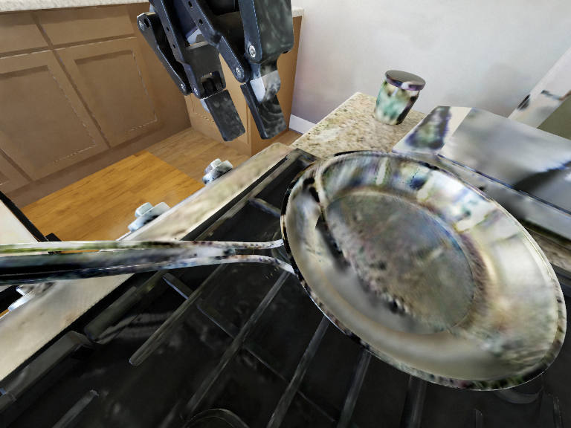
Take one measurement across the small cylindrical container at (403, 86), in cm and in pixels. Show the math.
Actual size ~ 8.2 cm
Edge pixels: (379, 92), (414, 103)
Apparent size = sqrt((414 - 379)**2 + (103 - 92)**2) = 37 px
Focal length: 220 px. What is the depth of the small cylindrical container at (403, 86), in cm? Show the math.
Distance = focal length * actual size / apparent size = 220 * 8.2 / 37 = 48.8 cm
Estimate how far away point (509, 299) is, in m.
0.223
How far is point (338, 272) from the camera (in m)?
0.239
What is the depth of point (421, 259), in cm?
26.0
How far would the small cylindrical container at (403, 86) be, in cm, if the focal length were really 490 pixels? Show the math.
Distance = focal length * actual size / apparent size = 490 * 8.2 / 37 = 108.6 cm
